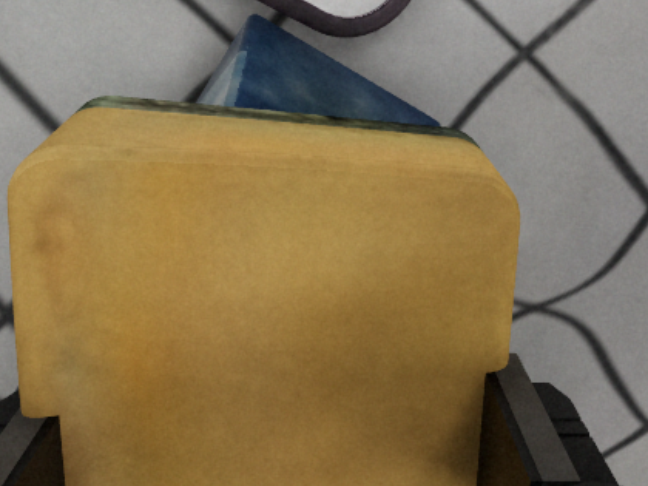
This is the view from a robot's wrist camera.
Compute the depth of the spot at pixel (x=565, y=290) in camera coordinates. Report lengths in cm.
Looks like 21.8cm.
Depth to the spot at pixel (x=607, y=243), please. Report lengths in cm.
About 21.4cm.
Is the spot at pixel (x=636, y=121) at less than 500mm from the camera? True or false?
true
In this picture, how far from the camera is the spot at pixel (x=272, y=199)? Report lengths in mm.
Looks like 125mm.
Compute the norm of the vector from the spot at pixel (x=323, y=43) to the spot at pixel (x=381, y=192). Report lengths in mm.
They're about 69mm apart.
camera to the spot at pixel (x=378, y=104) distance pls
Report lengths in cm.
Looks like 18.5cm.
